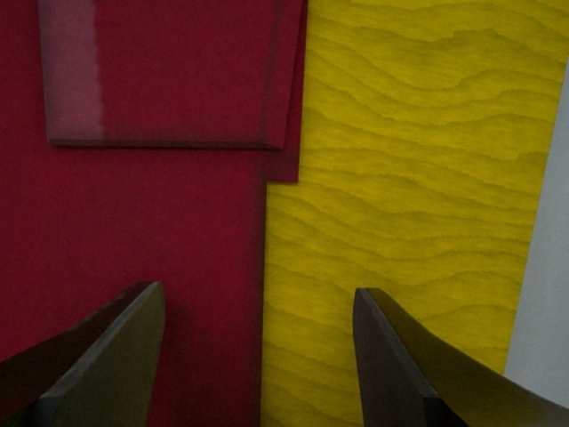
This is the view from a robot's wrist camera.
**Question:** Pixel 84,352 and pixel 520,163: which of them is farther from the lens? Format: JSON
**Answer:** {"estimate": "pixel 520,163"}

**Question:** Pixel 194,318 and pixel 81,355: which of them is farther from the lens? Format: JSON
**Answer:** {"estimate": "pixel 194,318"}

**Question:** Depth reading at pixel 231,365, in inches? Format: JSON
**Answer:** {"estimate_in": 6.4}

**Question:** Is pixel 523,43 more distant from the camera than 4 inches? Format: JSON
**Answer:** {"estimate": true}

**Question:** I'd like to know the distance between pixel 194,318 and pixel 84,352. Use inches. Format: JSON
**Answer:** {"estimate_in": 2.7}

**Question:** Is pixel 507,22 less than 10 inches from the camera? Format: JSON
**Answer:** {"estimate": true}

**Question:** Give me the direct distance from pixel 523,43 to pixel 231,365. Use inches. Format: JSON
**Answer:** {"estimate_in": 4.4}

